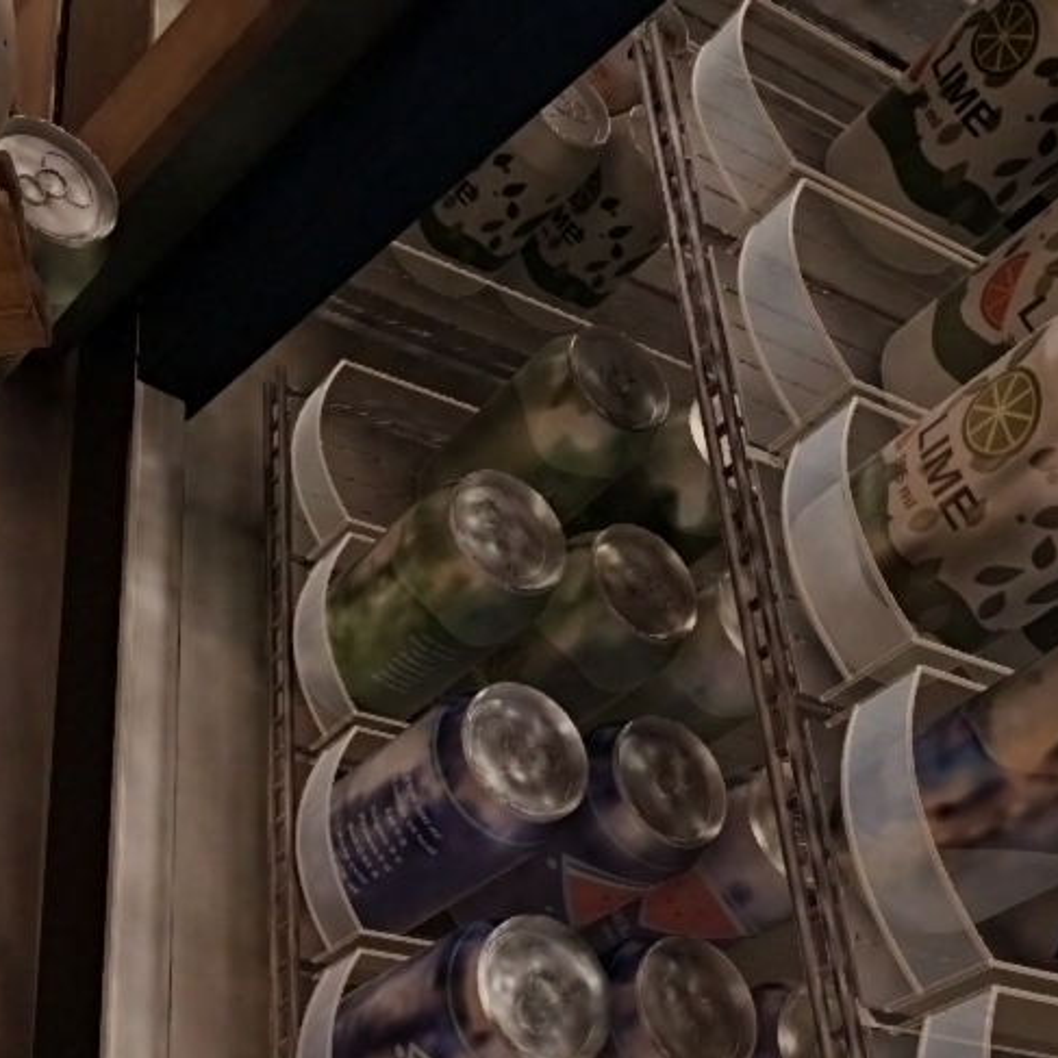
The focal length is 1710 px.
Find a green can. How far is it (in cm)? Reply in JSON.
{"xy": [437, 568], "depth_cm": 65.0}
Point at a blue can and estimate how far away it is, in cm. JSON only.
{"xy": [431, 841], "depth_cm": 61.9}
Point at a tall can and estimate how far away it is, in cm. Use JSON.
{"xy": [1046, 739], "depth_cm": 41.6}
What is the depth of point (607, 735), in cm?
65.3
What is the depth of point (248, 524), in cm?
84.1
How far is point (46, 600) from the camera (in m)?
0.81
